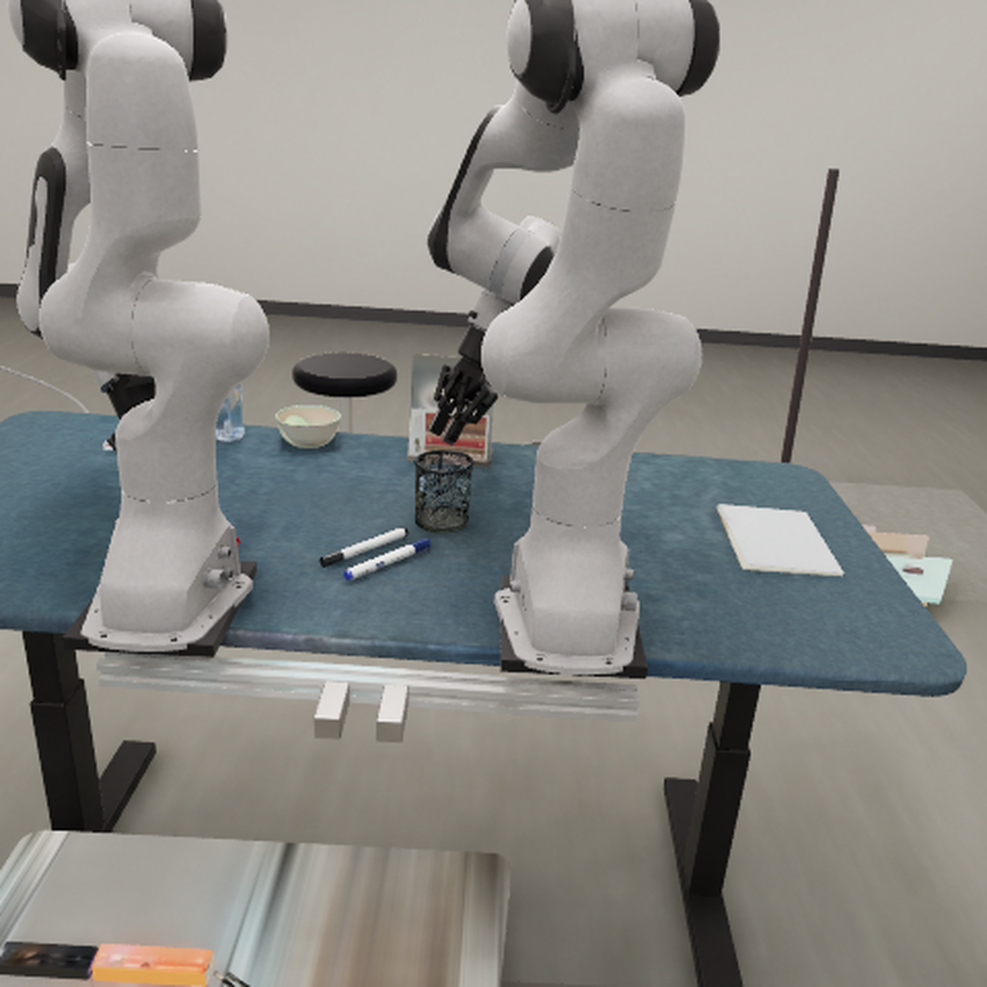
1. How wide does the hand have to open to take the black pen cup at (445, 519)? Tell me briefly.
Maybe 0.09 meters.
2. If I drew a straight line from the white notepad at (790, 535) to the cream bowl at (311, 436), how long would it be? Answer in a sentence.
I get 0.83 meters.
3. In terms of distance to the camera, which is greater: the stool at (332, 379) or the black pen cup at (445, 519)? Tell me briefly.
Farther: the stool
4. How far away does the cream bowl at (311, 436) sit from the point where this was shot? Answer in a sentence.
That's 1.65 meters.
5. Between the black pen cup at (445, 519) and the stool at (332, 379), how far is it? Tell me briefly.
Looks like 1.55 meters.
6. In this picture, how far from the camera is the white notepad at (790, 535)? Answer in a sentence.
The depth is 1.46 meters.
